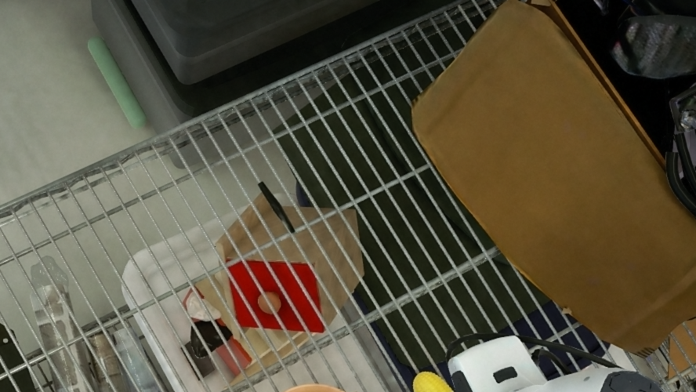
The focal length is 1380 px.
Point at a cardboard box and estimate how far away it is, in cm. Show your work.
Location: (574, 224)
Opposite edges: (463, 47), (689, 318)
Apparent size = √((689 − 463)² + (318 − 47)²) = 353 px
True size ≈ 36.0 cm
Depth = focal length × true size / apparent size = 1380 × 36.0 / 353 = 140.7 cm
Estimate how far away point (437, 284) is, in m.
1.479
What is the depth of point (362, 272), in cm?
171.1
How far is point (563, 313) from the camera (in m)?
1.481
